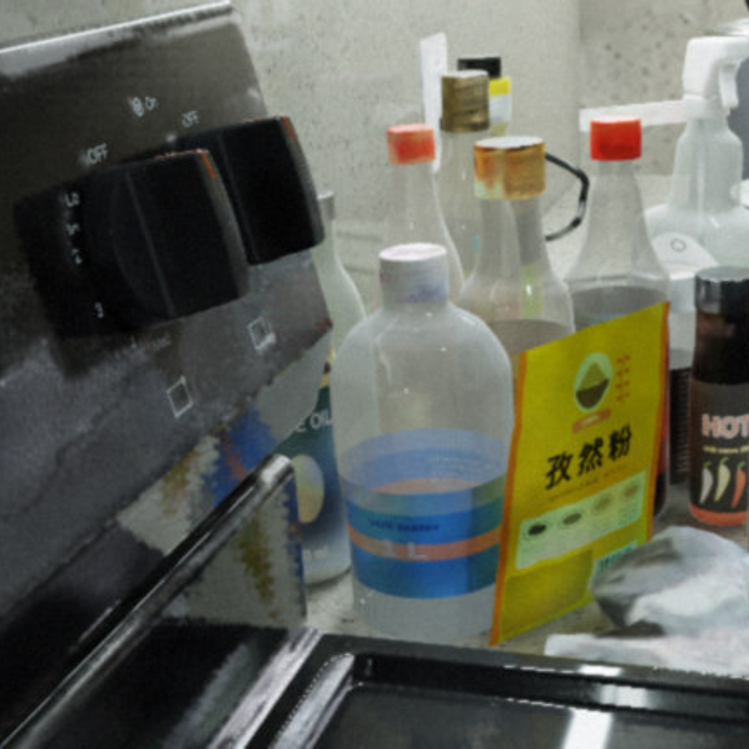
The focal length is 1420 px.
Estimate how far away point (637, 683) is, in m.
0.59
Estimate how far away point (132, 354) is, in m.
0.45
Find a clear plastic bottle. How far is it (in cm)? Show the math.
Pixel: (418, 536)
Opposite edges: (414, 244), (432, 641)
Span in pixels = sqrt((432 - 414)^2 + (641 - 244)^2) = 397 px
True span: about 20.8 cm
Distance from the camera = focal length * true span / span in pixels = 1420 * 20.8 / 397 = 74.4 cm
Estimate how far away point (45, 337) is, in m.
0.41
